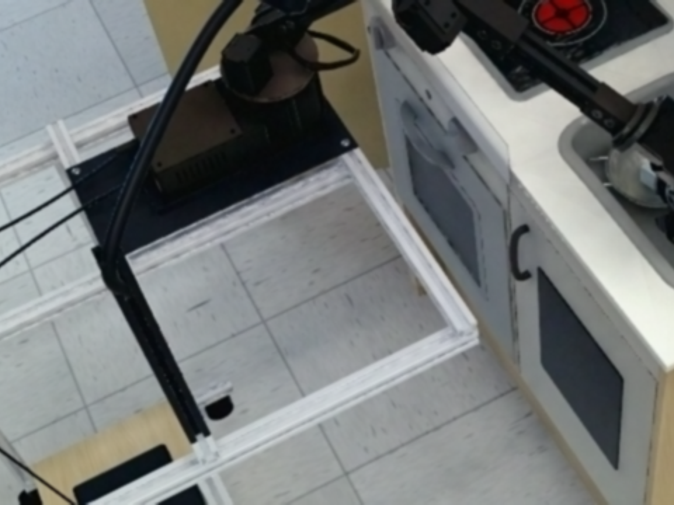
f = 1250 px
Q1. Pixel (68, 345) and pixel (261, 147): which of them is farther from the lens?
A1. Pixel (68, 345)

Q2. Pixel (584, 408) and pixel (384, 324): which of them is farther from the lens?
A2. Pixel (384, 324)

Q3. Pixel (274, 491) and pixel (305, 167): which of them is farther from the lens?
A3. Pixel (274, 491)

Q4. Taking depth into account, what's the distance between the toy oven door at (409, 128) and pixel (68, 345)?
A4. Approx. 0.81 meters

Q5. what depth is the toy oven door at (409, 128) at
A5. Approx. 1.47 meters

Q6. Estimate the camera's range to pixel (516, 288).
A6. Approx. 1.43 meters

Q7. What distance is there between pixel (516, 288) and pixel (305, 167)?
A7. Approx. 0.31 meters

